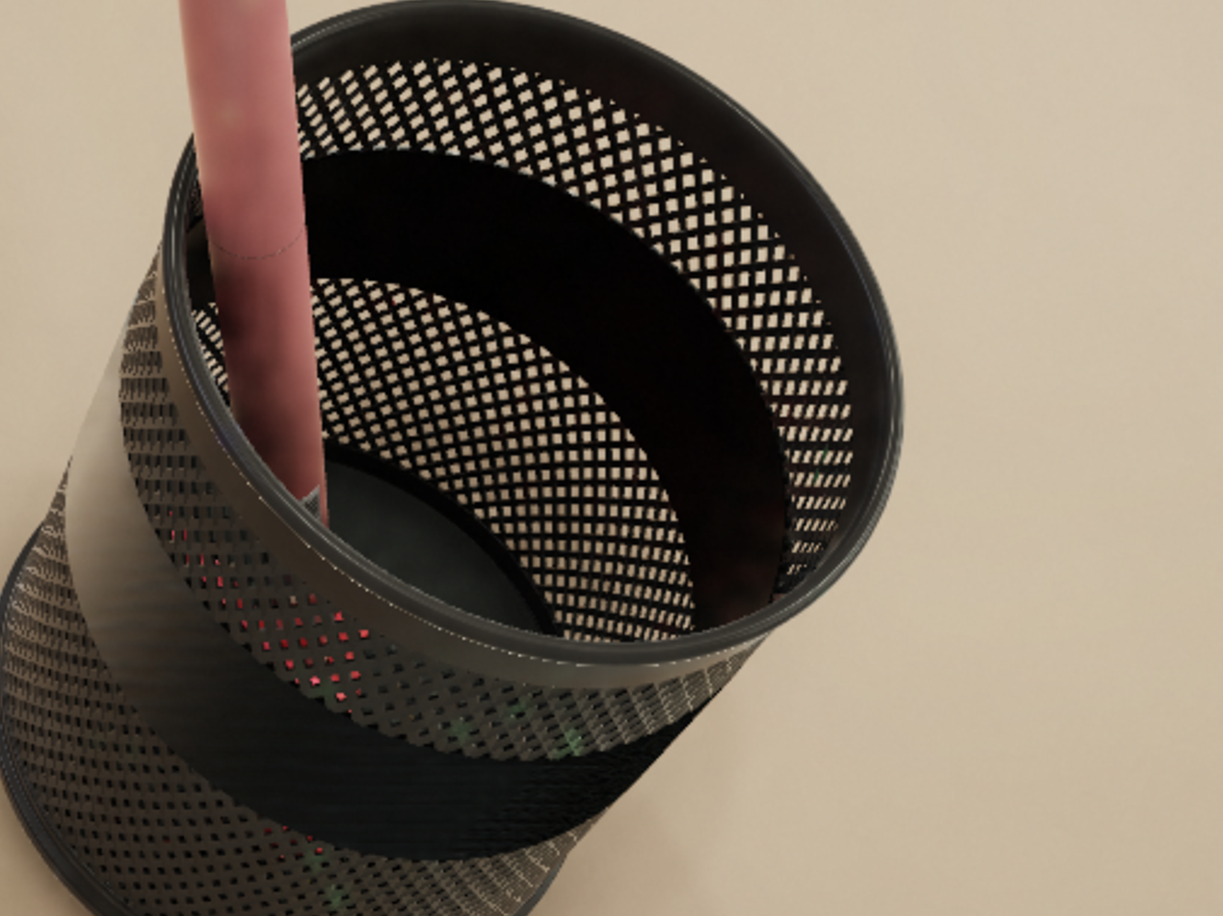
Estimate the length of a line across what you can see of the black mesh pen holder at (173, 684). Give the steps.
True size ≈ 12.5 cm
Edges: (45, 862), (745, 107)
Size in pixels = √((745 - 45)² + (862 - 107)²) = 1030 px
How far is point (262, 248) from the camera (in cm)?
27.6
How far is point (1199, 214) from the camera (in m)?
0.47
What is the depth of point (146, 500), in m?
0.29
